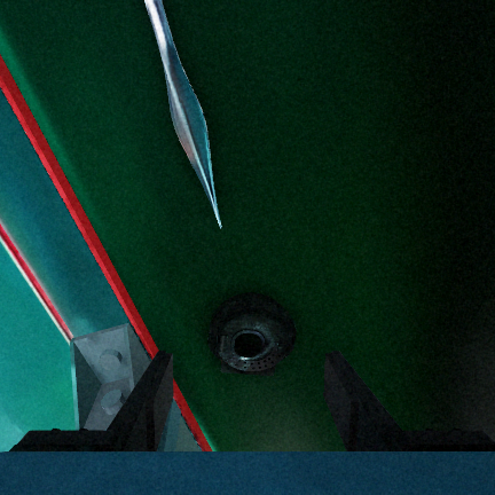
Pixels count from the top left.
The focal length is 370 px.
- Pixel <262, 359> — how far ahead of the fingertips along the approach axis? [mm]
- Approximately 36 millimetres
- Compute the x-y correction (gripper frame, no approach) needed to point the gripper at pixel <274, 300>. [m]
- Right: 0.016 metres and up: 0.025 metres
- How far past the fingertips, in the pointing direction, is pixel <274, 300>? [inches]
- Approximately 1.5 inches
